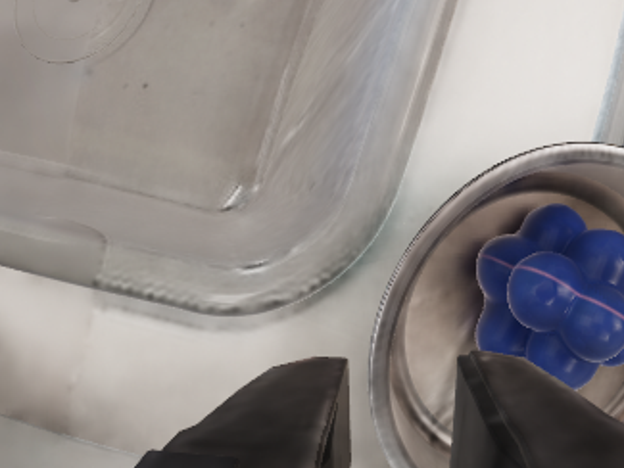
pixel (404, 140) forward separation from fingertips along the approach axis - 40 mm
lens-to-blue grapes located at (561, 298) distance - 93 mm
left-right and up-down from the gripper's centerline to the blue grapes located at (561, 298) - 35 mm to the right, then 14 mm up
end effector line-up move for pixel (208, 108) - 63 mm to the left, then 66 mm up
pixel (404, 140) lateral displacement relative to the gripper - 4 mm to the right
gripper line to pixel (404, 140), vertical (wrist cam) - 47 mm up
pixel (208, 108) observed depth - 154 mm
